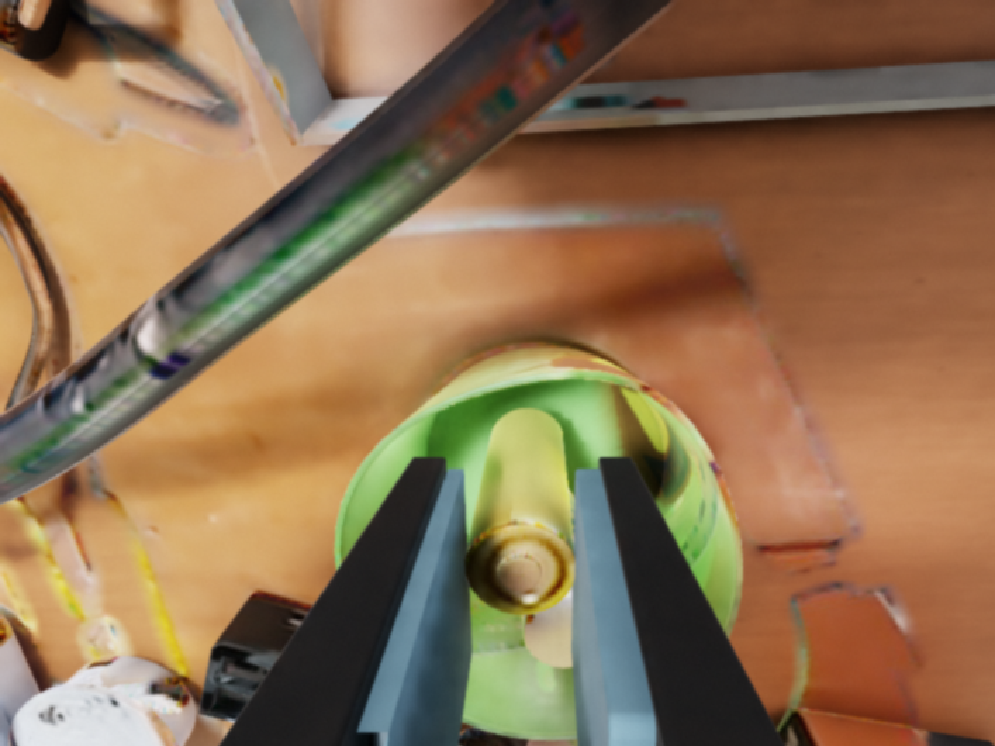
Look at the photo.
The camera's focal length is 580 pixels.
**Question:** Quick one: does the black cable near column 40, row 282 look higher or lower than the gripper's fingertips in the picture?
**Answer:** Higher.

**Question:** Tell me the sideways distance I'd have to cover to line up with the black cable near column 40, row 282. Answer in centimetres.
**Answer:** Left 9.8 cm.

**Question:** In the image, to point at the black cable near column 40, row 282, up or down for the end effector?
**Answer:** Up.

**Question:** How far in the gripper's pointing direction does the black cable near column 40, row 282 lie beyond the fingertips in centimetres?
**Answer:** 5.2 cm.

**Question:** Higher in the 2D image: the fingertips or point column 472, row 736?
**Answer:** The fingertips.

